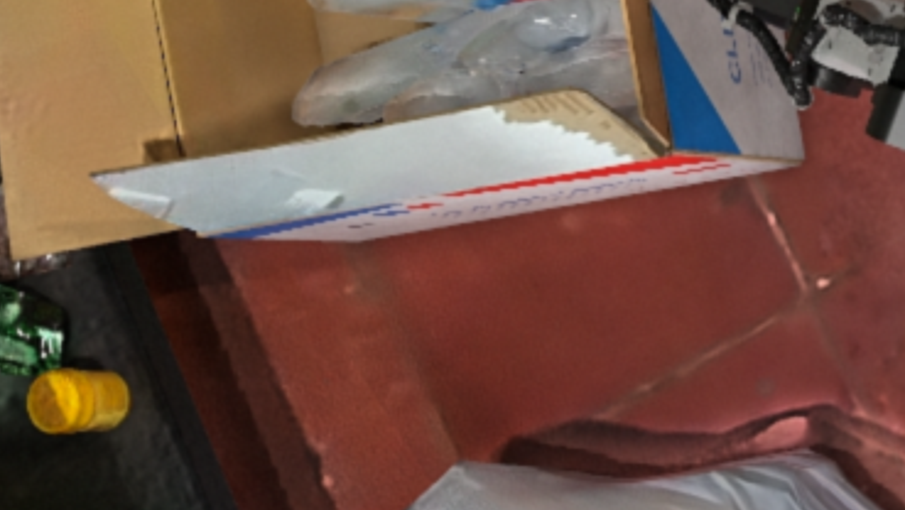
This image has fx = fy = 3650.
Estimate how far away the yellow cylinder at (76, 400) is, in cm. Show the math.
Actual span ≈ 7.6 cm
Edges: (27, 400), (131, 400)
Apparent span = 131 - 27 = 104 px
Depth = focal length * actual span / apparent span = 3650 * 7.6 / 104 = 266.7 cm
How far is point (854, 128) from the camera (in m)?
2.483
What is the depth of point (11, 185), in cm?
254.6
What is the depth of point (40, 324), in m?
2.617
